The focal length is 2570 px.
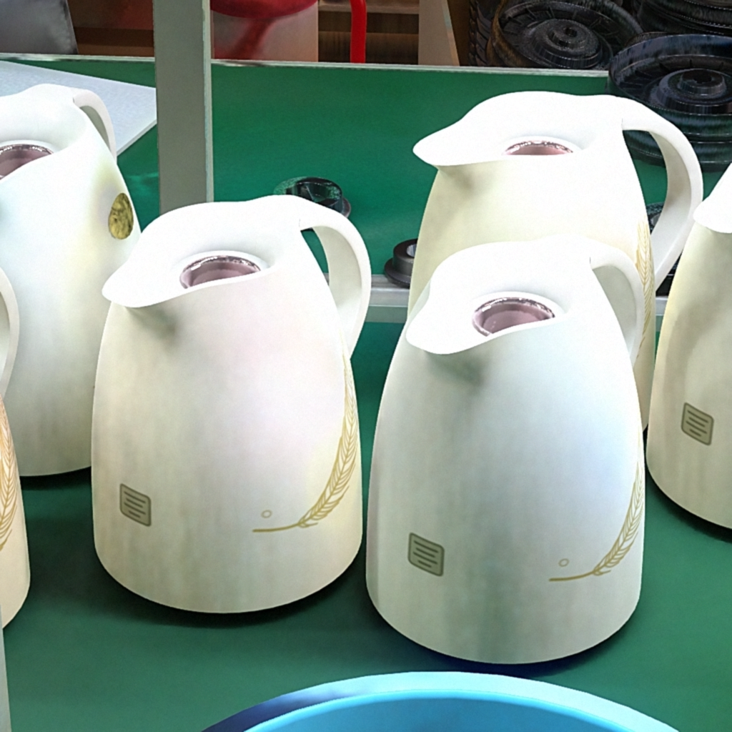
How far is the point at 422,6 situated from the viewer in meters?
2.42

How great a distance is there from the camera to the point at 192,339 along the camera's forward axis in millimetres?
1316

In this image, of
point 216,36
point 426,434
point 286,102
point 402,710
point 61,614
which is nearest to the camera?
point 402,710

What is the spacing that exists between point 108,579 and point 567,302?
30.6 centimetres

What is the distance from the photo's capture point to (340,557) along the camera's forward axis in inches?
55.41

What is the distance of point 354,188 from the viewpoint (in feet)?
5.93

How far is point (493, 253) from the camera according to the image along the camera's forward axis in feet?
4.41

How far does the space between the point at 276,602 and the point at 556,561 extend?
0.16 metres

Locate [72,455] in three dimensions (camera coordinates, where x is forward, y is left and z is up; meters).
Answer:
(1.493, 0.170, -0.052)

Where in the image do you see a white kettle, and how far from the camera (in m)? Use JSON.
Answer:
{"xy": [231, 289], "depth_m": 1.313}

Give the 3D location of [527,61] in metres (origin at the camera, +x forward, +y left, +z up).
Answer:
(2.146, -0.135, 0.255)

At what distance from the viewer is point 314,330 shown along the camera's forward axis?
134.2cm

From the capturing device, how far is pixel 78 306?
1.45 metres

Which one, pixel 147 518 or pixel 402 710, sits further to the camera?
pixel 147 518

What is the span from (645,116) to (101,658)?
44.2 centimetres

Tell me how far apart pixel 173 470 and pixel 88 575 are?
0.12 meters

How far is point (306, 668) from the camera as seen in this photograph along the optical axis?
1.36 m

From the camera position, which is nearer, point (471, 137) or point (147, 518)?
point (147, 518)
